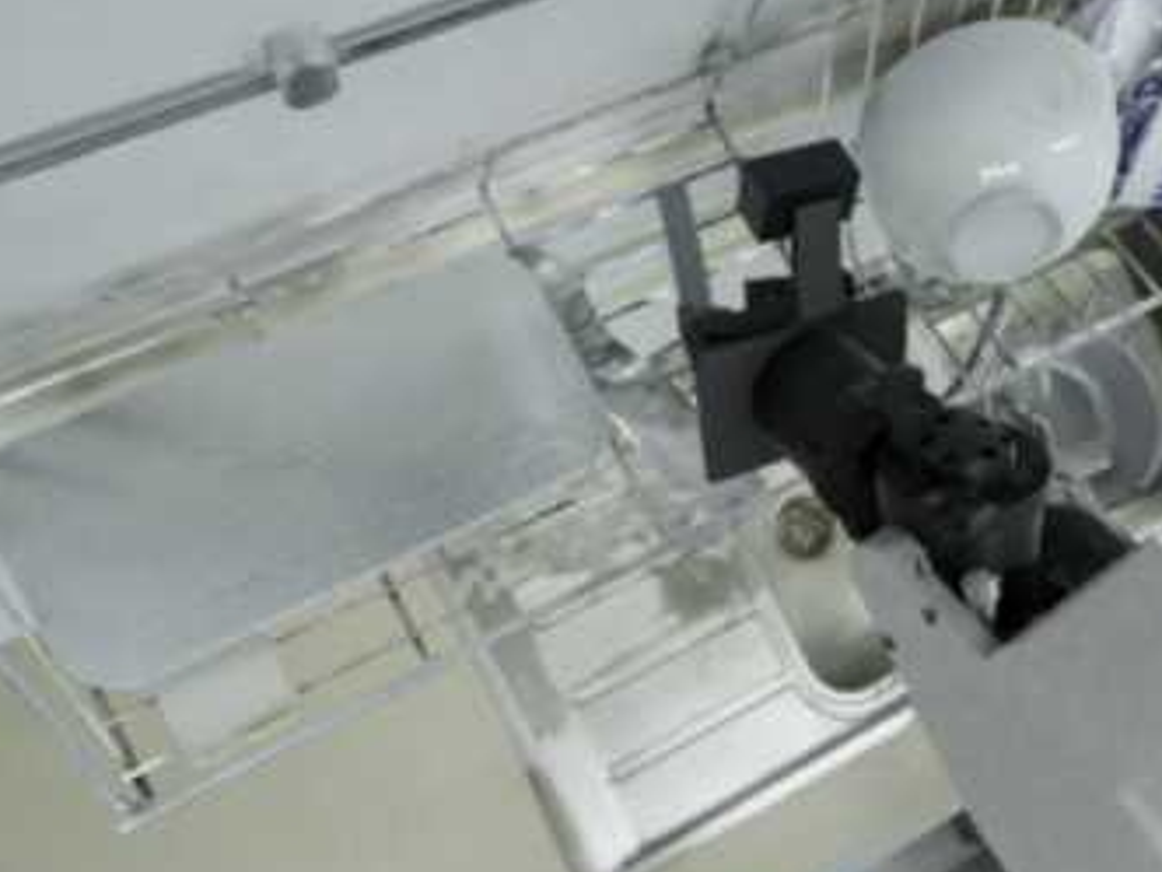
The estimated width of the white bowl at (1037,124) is 128 millimetres.
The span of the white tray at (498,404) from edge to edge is 119 millimetres.
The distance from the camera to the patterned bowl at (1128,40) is 598 millimetres.
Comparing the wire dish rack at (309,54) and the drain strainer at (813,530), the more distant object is the drain strainer.
